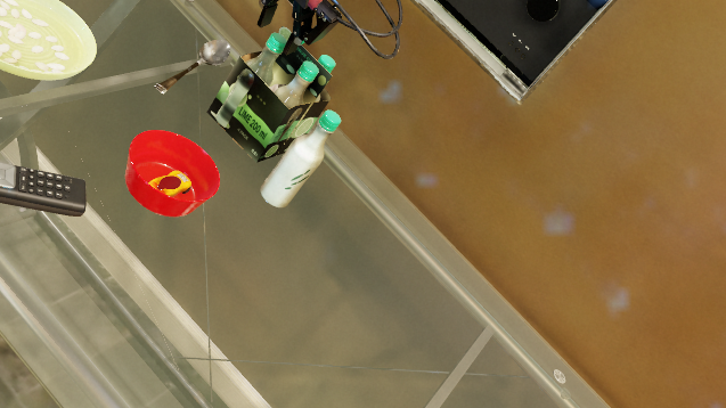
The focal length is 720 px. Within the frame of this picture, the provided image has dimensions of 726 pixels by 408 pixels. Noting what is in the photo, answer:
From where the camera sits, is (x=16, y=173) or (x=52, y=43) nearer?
(x=16, y=173)

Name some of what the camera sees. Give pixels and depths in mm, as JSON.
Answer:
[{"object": "red bowl", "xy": [155, 148], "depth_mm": 934}, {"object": "bottle", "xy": [295, 90], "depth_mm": 1018}, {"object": "silver spoon", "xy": [220, 48], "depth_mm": 1199}, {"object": "green plate", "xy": [57, 14], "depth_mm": 1028}, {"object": "remote control", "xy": [32, 189], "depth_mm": 775}]

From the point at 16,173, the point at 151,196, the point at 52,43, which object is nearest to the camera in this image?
the point at 16,173

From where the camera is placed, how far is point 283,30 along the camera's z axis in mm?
1044

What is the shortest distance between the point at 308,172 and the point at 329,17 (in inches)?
9.69

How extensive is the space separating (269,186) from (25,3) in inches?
16.70

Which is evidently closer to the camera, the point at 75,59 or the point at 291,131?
the point at 75,59

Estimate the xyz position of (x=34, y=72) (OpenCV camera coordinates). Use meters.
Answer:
(-0.410, -0.164, 0.902)

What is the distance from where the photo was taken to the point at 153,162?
94.3cm

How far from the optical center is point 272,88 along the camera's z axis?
41.15 inches

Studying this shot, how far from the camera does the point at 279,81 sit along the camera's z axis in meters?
1.07

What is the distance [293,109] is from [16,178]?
38.3cm

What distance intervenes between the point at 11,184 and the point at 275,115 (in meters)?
0.37

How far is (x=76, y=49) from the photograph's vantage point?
1006mm

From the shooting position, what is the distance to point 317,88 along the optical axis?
1.04 metres

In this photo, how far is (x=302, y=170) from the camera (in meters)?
0.98

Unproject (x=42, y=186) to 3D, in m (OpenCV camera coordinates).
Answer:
(-0.349, -0.019, 0.788)

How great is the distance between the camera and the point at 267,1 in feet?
3.17
